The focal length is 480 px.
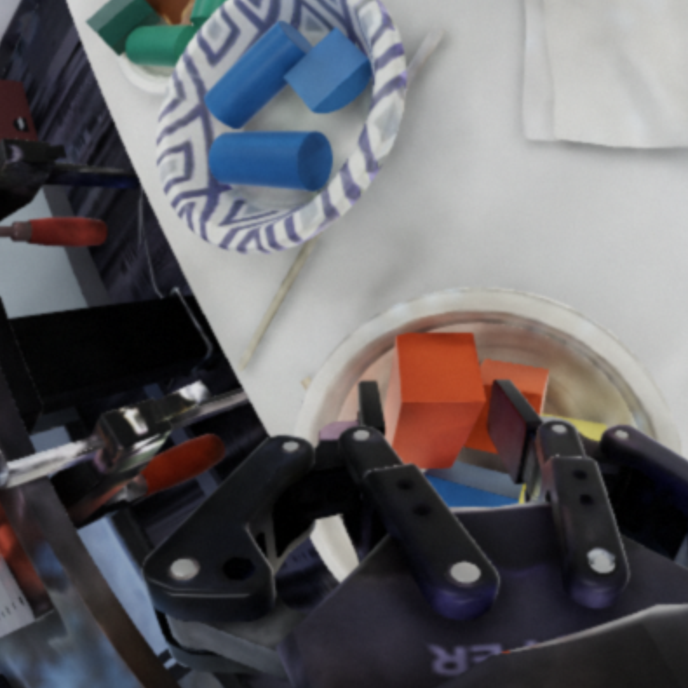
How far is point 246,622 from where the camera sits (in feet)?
0.239

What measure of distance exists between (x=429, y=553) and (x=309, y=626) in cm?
2.3

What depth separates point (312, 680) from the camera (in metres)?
0.058

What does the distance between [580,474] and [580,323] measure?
59 millimetres

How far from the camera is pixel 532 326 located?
15.3 centimetres

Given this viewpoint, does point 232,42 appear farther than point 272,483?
Yes

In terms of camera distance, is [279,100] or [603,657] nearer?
[603,657]

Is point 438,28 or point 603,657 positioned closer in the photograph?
point 603,657

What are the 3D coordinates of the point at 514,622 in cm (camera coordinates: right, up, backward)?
(2.8, -4.6, -6.5)

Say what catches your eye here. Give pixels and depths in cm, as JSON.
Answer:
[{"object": "orange-red block", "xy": [434, 387], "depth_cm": 15.9}, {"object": "blue cylinder", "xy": [272, 155], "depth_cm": 20.8}, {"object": "white paper napkin", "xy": [631, 32], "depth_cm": 14.2}, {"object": "blue half-round block", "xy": [324, 65], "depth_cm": 20.0}]

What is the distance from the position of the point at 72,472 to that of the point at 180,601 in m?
0.172

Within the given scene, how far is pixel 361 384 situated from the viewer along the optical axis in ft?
0.528

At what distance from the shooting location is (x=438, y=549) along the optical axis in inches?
2.96

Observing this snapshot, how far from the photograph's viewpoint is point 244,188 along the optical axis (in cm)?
25.2

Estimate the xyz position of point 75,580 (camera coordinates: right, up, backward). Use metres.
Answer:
(-0.113, -0.103, -0.163)

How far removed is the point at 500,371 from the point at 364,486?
0.352ft

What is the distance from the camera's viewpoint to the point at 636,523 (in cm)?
11.2

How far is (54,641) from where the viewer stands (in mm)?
201
